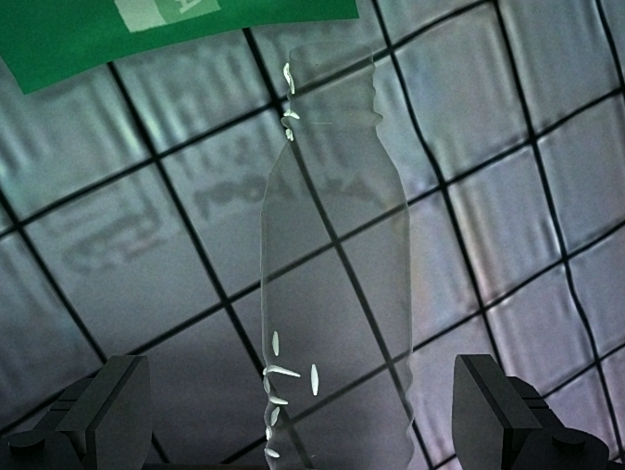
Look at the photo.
How far does the camera sit from point (227, 6)? I need it in cm. A rough figure will do. Reply in plain English.
Looks like 19 cm.

If I'm looking through this camera, how far away is point (31, 460)? I need it in cm. A rough figure will do. Reply in plain English.
Around 10 cm.

How far does point (574, 452) lie from the point of view of this shot? I need it in cm. A rough figure will do. Reply in plain English.
Roughly 10 cm.

So how far away from us is the clear bottle at (329, 266) in this picture? I need it in cm. A rough figure will do. Reply in plain English.
Roughly 17 cm from the viewpoint.

Let me know the depth of point (224, 31). I need it in cm. A rough figure will do. Reply in plain English.
I'd estimate 19 cm.

How far does the camera sit from point (233, 14)? I need it in cm. A rough figure will do. Reply in plain English.
Point (233, 14) sits about 19 cm away.

Find the real distance, not the image one, between point (31, 460) and the clear bottle at (329, 266). I need it in cm. A rough figure will do. Reply in plain English.
Estimated: 9 cm.

I need the actual distance from point (227, 6) to point (478, 463), not the on-screen one. I need it in cm. A rough figure will do. Reply in plain English.
roughly 13 cm

